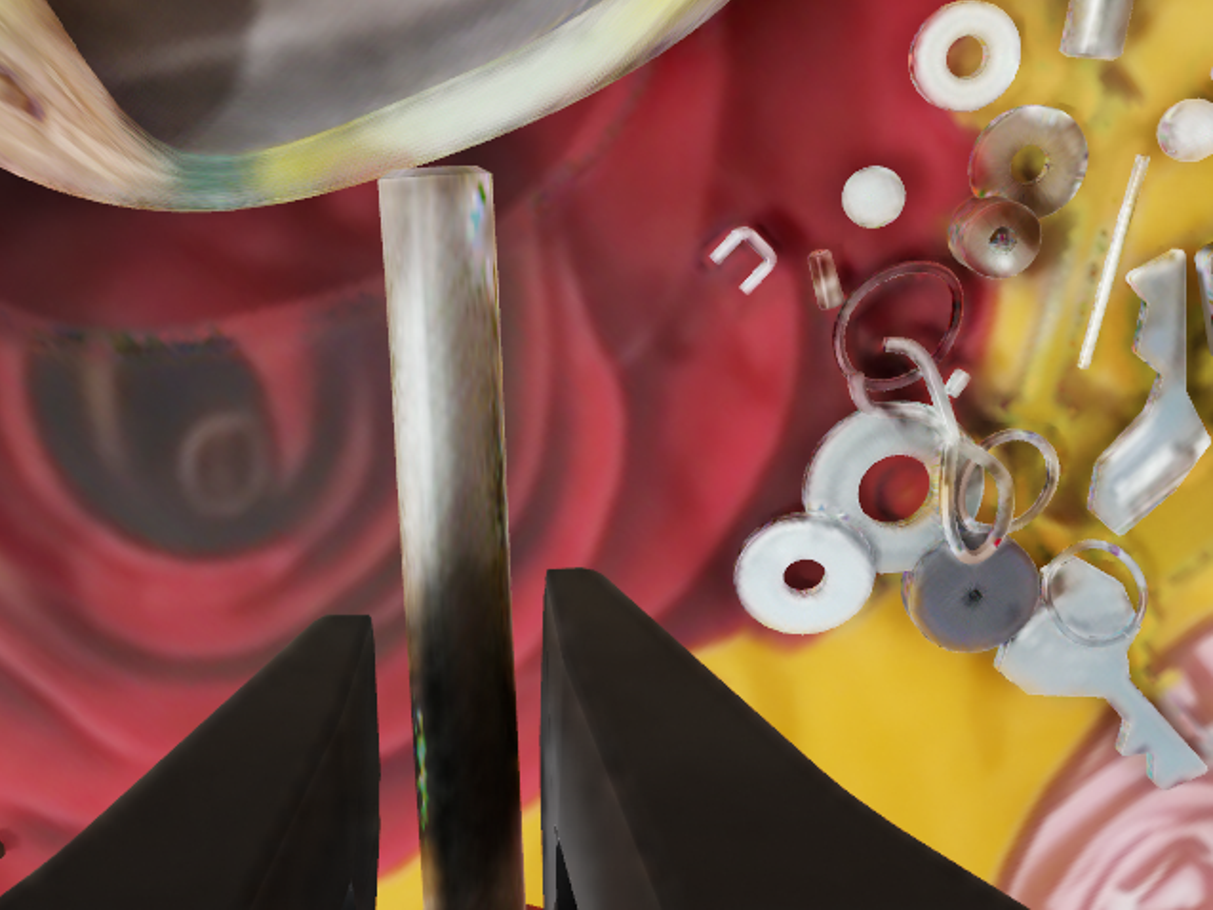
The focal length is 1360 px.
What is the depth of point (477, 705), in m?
0.07
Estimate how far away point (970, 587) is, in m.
0.22
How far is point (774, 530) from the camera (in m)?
0.21
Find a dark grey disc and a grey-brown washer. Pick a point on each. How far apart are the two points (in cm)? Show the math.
Dark grey disc: at (943, 602), depth ≈ 21.6 cm
Grey-brown washer: at (1061, 176), depth ≈ 19.7 cm
Difference across the image ≈ 6.5 cm
Depth difference = 21.6 - 19.7 = 1.9 cm
Total distance = √(difference across the image² + depth difference²) = √(6.5² + 1.9²) = 6.8 cm
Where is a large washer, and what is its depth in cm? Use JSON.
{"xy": [901, 436], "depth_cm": 20.9}
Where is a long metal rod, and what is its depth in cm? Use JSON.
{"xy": [475, 593], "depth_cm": 7.3}
